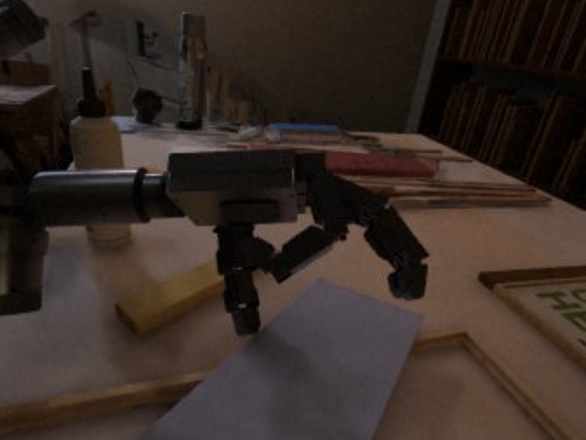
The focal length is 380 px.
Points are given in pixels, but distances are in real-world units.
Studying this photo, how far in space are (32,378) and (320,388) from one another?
268 mm

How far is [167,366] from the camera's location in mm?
382

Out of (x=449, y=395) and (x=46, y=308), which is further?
(x=46, y=308)

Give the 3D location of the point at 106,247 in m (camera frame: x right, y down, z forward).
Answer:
(-0.273, 0.040, 0.553)

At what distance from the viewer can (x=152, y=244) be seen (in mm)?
579

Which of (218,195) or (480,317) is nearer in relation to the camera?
(218,195)

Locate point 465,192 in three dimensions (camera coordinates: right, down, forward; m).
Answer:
(0.408, -0.067, 0.891)

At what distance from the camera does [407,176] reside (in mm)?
947

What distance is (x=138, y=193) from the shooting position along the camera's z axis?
321mm

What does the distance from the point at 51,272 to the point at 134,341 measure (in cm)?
18.1

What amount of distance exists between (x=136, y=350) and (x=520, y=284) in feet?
1.757

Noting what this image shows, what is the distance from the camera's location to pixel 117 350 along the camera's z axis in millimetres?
392

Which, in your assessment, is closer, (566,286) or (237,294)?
(237,294)

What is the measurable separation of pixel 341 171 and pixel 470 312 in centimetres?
46.3

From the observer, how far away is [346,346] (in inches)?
14.96

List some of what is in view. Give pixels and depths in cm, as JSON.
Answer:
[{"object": "tall thermos", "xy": [190, 60], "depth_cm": 107.0}, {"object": "yellow block", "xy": [202, 280], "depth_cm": 47.7}]

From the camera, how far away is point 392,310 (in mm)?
436

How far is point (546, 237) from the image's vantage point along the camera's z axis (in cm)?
77.2
